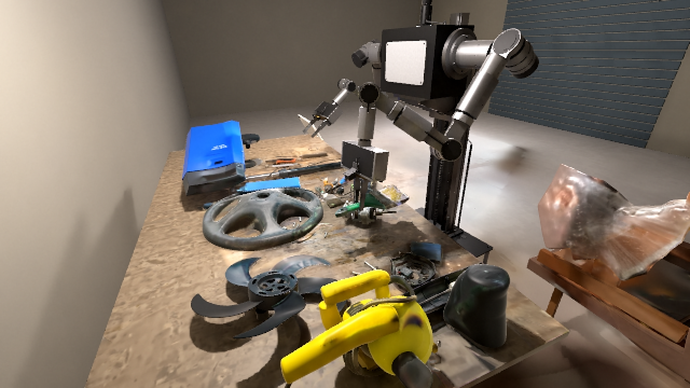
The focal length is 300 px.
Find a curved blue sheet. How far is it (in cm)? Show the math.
Location: (435, 249)
Edges: (410, 249), (440, 252)
Span in pixels = √((440 - 410)² + (252 - 249)²) = 30 px
Physical span ≈ 8.3 cm
Distance from the camera = focal length · physical span / span in pixels = 300 · 8.3 / 30 = 83.0 cm
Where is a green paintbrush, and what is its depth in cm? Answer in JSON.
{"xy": [390, 198], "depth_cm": 91.2}
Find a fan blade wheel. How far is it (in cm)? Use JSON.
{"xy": [287, 277], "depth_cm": 74.2}
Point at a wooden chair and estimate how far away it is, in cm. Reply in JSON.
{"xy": [599, 273], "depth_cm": 102.2}
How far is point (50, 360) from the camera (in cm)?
83.2
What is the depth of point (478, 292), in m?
0.57
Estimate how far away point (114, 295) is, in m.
1.29
